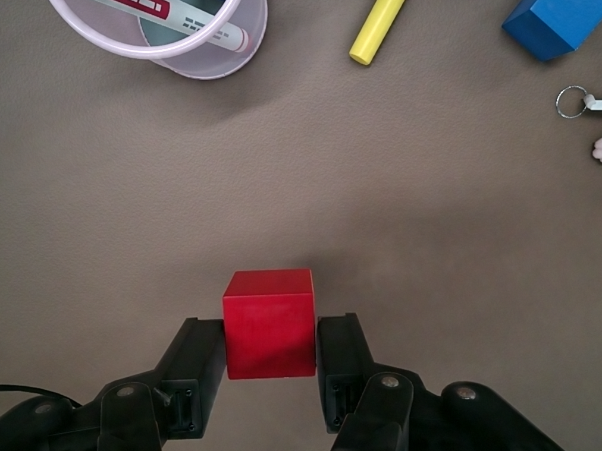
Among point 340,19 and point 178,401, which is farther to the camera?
point 340,19

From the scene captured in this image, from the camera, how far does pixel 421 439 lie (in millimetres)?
104

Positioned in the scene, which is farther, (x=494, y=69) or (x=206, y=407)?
(x=494, y=69)

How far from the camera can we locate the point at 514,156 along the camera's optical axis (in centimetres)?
27.4

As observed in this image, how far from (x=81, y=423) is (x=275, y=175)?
0.643 ft

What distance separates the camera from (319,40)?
0.262 m

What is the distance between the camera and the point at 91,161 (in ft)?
0.912

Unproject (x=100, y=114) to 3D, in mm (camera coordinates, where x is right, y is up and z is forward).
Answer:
(-129, 72, 272)

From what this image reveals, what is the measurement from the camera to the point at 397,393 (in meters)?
0.106

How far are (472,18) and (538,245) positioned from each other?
15.4 centimetres

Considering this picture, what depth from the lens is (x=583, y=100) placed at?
26.2 cm

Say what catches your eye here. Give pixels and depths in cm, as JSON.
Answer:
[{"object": "yellow highlighter", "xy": [373, 36], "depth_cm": 24.8}, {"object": "pink plush animal keyring", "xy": [598, 103], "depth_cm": 25.2}, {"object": "red block", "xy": [262, 328], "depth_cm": 16.0}]

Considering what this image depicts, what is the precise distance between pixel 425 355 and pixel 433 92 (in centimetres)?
18.2

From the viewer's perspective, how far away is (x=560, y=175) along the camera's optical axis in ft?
0.907

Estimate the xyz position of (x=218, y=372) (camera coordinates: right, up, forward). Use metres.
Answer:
(-0.029, -0.051, 0.146)

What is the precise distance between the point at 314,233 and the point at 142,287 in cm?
12.6

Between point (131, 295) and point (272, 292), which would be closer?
point (272, 292)

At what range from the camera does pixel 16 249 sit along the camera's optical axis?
11.43 inches
